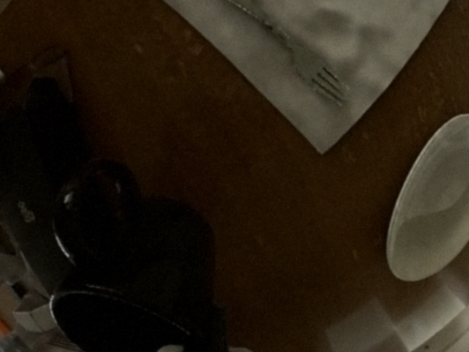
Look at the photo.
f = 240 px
Prompt: What is the projected distance from the fingertips to the silver fork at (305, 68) along the approach direction? Answer in inches. No need to be exact. Tell me briefly.
Response: Approximately 4 in.

Prompt: Would you say the white plate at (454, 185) is less than 30 in from the gripper's fingertips? Answer yes or no.
Response: Yes

Prompt: How far do the fingertips need to slide left or right to match up with the silver fork? Answer in inches. No need to be exact. Tell me briefly.
Response: 3 in to the right, more or less.

